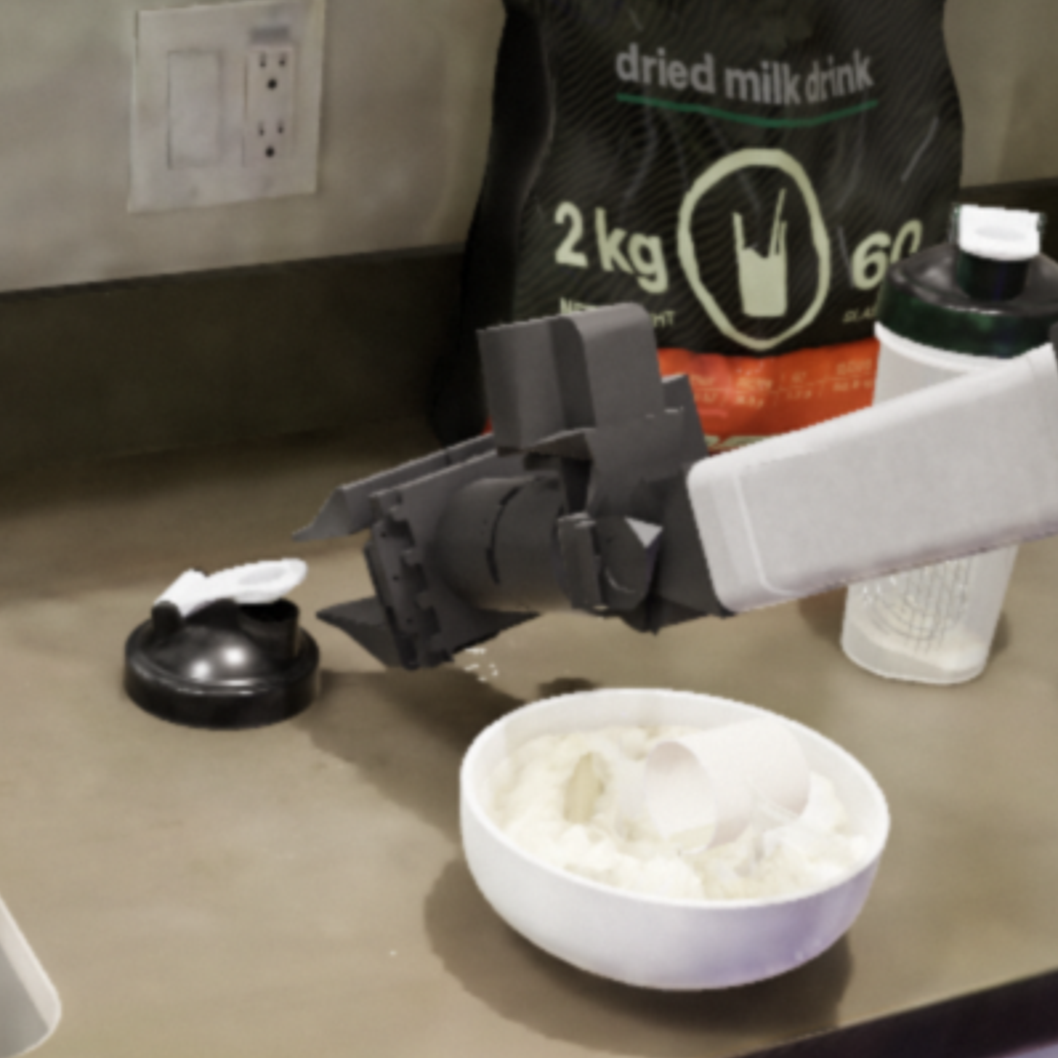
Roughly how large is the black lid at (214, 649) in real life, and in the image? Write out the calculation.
Physical size ≈ 9.4 cm
Opposite edges: (125, 660), (313, 639)
Size in pixels = √((313 − 125)² + (660 − 639)²) = 189 px
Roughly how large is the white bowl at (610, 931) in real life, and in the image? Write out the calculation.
Physical size ≈ 16.2 cm
Opposite edges: (463, 838), (884, 838)
Size in pixels = 884 − 463 = 421 px
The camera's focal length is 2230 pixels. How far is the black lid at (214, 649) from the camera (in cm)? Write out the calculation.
Distance = focal length × physical size / size in pixels = 2230 × 9.4 / 189 = 110.9 cm
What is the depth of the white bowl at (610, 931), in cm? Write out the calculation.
Distance = focal length × physical size / size in pixels = 2230 × 16.2 / 421 = 85.8 cm
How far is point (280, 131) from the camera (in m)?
1.287
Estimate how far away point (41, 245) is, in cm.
127.2
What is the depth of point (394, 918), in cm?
91.3
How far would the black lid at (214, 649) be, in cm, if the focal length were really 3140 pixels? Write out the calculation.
Distance = focal length × physical size / size in pixels = 3140 × 9.4 / 189 = 156.2 cm
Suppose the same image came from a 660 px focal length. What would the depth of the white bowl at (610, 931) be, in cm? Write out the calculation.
Distance = focal length × physical size / size in pixels = 660 × 16.2 / 421 = 25.4 cm
